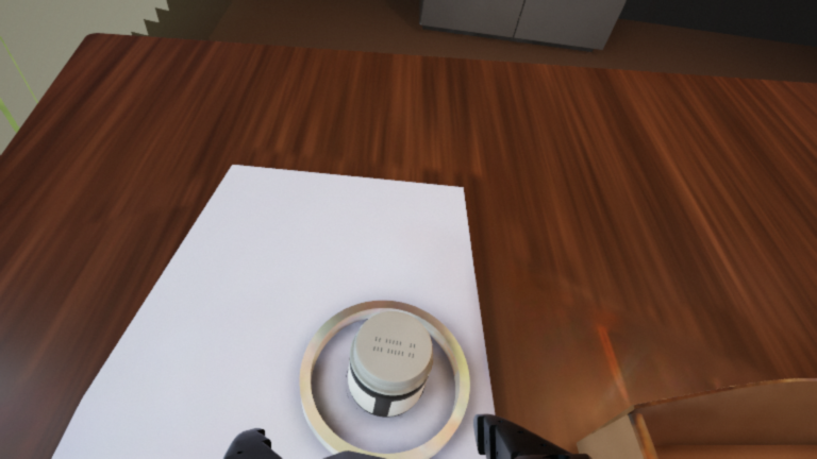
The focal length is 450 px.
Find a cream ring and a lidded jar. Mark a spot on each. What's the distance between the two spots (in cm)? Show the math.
Cream ring: pixel (314, 419), depth ~ 22.3 cm
Lidded jar: pixel (390, 403), depth ~ 22.0 cm
Offset in the image plane ~ 3.9 cm
Depth offset = 22.3 - 22.0 = 0.3 cm
Straight-line distance = sqrt(offset in the image plane**2 + depth offset**2) = sqrt(3.9**2 + 0.3**2) = 3.9 cm
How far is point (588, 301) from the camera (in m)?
0.309
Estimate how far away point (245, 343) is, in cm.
25.6
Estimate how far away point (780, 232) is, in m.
0.383
